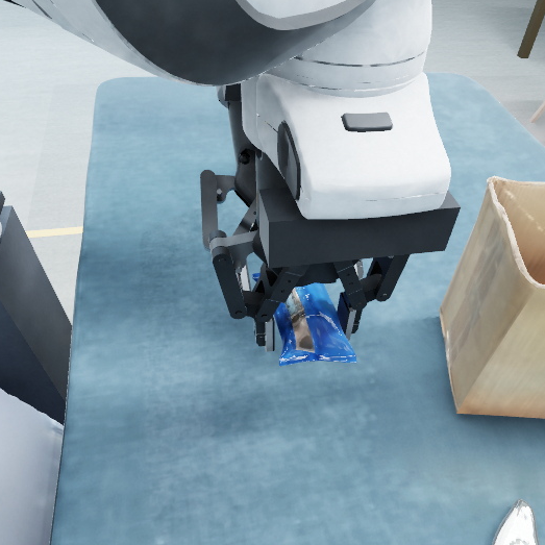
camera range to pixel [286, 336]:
351 mm
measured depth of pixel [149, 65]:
146 mm
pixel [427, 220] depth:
218 mm
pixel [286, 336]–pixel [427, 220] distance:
165 mm
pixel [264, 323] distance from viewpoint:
347 mm
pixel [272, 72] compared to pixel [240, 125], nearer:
pixel [272, 72]
